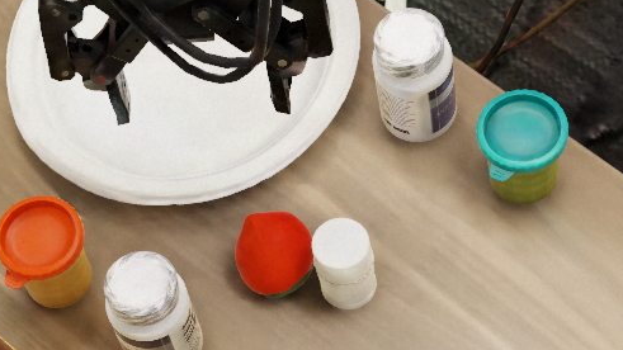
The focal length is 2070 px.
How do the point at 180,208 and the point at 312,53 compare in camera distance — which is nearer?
the point at 312,53

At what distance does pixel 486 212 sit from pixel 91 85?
25.9 cm

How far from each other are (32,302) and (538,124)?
31.2 centimetres

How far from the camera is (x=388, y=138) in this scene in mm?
1239

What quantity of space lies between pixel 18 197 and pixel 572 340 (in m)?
0.343

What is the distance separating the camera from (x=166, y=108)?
1265 mm

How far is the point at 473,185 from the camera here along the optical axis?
1.218 m

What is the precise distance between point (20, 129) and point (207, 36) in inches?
9.21

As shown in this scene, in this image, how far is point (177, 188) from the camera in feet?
3.989

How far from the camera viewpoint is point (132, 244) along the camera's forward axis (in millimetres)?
1224

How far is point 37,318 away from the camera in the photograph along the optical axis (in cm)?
120.7

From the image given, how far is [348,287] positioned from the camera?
1.161 m

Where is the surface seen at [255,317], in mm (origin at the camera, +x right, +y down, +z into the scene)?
(-32, 82, 1192)

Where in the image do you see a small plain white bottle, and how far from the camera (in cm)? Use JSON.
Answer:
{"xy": [344, 298], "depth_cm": 117.5}

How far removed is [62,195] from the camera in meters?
1.245

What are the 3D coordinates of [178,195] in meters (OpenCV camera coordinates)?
(-0.078, 0.012, 1.213)

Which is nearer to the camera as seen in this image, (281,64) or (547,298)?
(281,64)
